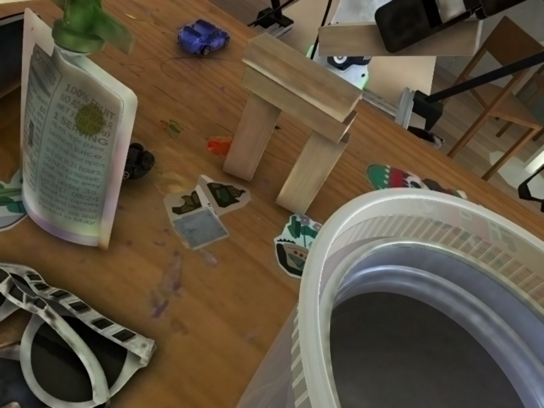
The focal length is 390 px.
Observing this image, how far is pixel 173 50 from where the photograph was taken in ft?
1.35

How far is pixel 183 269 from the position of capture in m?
0.24

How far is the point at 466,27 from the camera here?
173 mm

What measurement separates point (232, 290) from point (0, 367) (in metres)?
0.12

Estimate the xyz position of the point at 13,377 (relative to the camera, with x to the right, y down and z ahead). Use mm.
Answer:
(-114, 76, 174)

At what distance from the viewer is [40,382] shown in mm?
173

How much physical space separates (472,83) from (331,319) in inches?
43.09

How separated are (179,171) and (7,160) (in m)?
0.11

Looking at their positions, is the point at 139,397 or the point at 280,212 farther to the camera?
the point at 280,212

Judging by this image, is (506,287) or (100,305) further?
(100,305)

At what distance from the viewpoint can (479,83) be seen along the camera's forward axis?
1028 mm

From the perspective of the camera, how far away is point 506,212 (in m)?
0.43

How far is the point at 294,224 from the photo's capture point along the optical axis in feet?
0.99

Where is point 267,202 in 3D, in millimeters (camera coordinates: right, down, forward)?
(-4, -1, 307)

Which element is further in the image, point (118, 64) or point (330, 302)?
point (118, 64)

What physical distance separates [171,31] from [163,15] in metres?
0.04

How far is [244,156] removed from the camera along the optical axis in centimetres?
29.8
